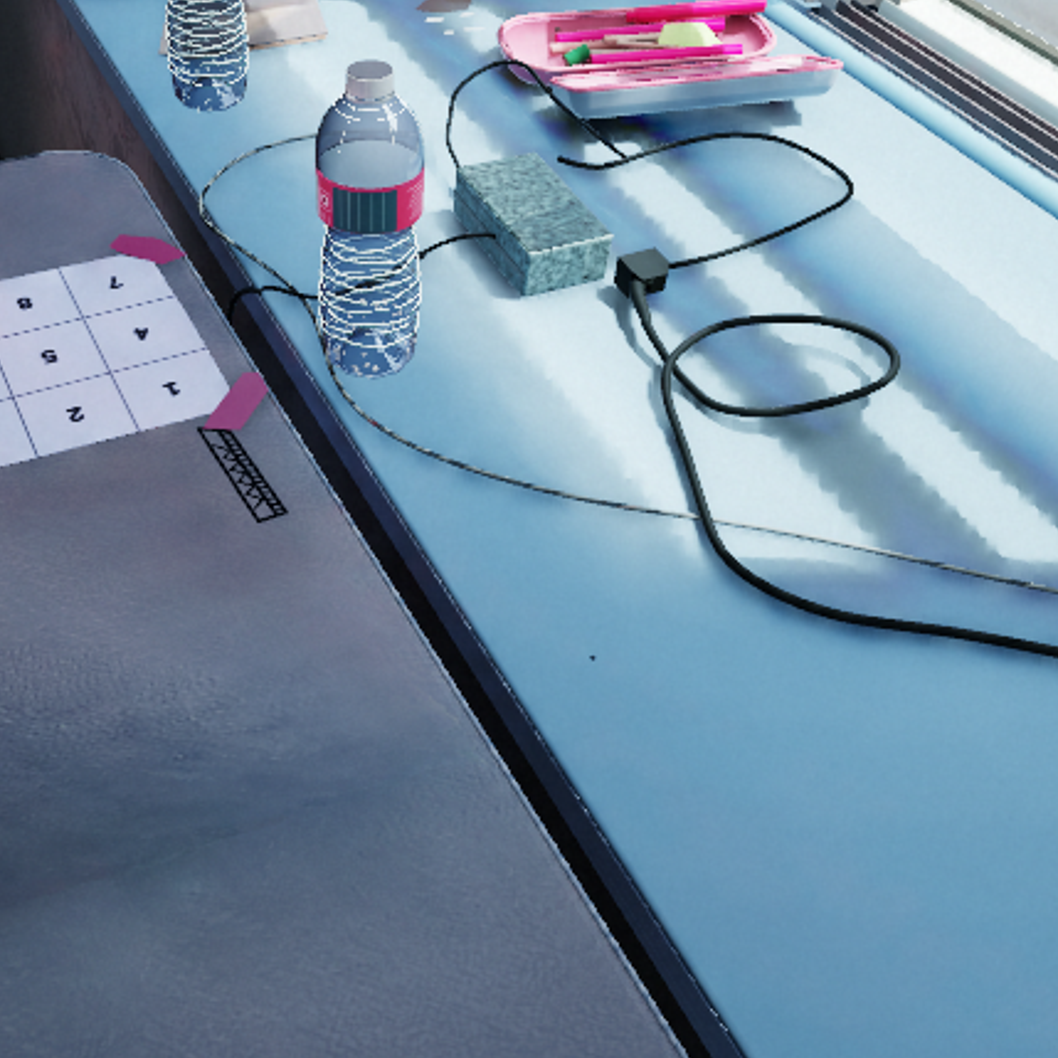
To fit around the speckled power adapter at [575, 240], the fingers should spread 7 centimetres.
Weighing the white paper at [40, 351] against the pink pencil case at [593, 99] for camera distance, the nearer is the white paper.
From where the picture was taken, the speckled power adapter at [575, 240] is about 92 centimetres away.
